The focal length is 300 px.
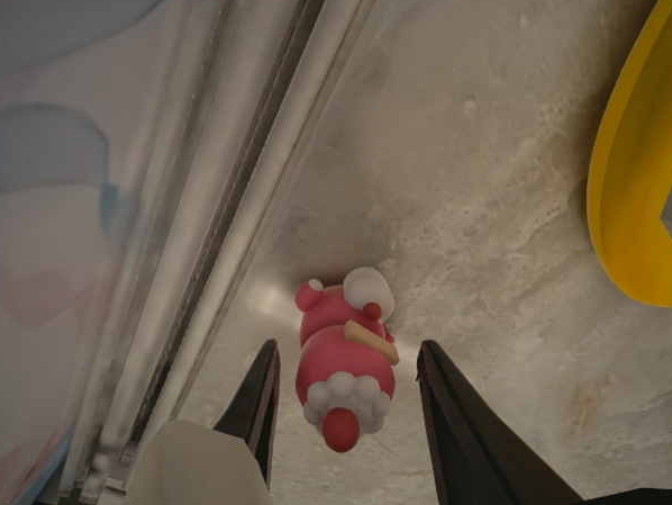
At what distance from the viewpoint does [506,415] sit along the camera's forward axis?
0.175 meters

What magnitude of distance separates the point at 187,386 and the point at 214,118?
161 mm

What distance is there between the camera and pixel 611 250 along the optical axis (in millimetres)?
115

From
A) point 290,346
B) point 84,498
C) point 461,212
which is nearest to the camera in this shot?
point 461,212

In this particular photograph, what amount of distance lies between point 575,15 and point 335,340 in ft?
0.442

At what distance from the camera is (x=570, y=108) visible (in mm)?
113

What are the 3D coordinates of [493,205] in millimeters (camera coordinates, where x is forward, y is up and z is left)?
(127, 20, -65)

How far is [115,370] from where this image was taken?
215 mm

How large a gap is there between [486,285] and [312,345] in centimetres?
8.8

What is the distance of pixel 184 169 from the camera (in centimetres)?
16.1

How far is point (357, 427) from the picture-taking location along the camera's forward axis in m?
0.087

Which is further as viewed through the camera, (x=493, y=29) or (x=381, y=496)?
(x=381, y=496)

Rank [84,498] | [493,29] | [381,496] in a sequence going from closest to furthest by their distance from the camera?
[493,29], [381,496], [84,498]

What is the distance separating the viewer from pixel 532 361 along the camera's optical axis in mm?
160

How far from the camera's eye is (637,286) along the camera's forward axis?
0.392 ft

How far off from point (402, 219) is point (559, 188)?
2.51 inches

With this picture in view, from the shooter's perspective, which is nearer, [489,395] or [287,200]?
[287,200]

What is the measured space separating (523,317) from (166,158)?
19.5 centimetres

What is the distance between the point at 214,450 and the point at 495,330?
0.537 feet

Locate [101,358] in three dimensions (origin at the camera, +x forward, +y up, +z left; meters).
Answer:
(0.199, -0.072, 0.160)

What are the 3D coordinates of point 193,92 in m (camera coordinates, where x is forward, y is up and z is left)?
(0.140, 0.076, 0.068)

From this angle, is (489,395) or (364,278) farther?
(489,395)

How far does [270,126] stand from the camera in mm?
206
